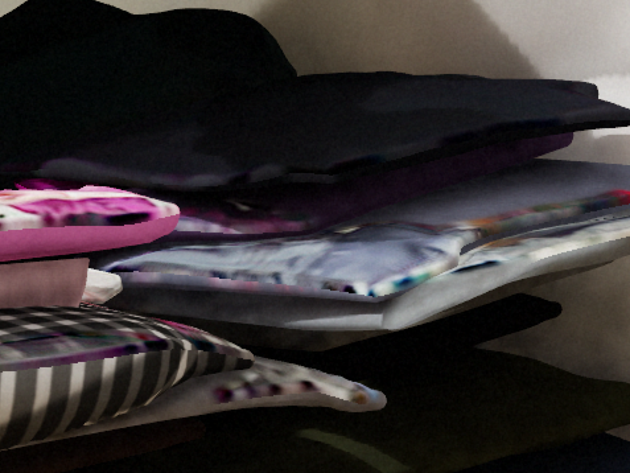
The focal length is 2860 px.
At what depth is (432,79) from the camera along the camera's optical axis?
5.212ft

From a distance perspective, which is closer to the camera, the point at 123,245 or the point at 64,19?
the point at 123,245

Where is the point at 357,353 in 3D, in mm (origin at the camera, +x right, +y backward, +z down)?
(22, -1518, 62)

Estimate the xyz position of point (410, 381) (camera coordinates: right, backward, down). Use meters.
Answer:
(0.052, -1.561, 0.079)

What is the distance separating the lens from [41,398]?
1.237 meters

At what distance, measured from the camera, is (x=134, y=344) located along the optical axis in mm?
1275

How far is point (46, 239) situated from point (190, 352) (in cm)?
9.4

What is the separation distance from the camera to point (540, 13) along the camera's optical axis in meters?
1.652

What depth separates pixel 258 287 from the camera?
1395 mm

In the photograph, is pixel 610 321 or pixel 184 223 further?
pixel 610 321

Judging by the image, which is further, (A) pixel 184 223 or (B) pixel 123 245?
(A) pixel 184 223

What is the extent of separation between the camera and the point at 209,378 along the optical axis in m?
1.344

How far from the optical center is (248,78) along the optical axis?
1.709 m

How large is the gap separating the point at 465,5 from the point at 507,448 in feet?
1.061

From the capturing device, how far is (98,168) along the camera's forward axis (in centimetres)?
148.0

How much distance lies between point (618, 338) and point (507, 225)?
0.704 feet

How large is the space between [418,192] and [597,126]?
0.353 feet
